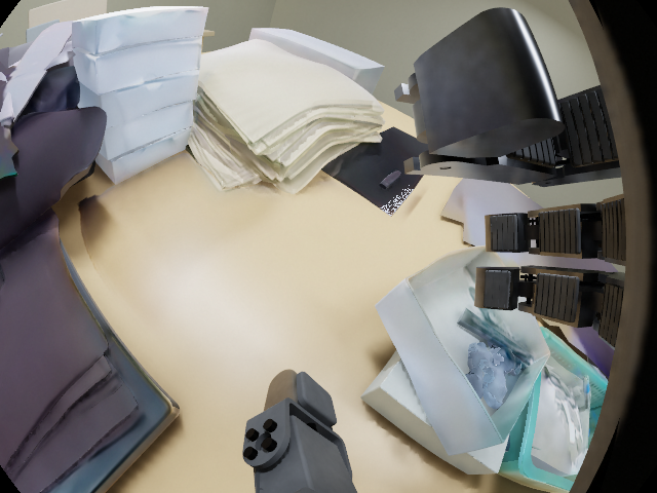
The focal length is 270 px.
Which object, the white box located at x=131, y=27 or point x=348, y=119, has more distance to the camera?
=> point x=348, y=119
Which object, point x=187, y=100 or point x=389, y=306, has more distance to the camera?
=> point x=187, y=100
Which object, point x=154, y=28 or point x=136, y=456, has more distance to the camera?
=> point x=154, y=28
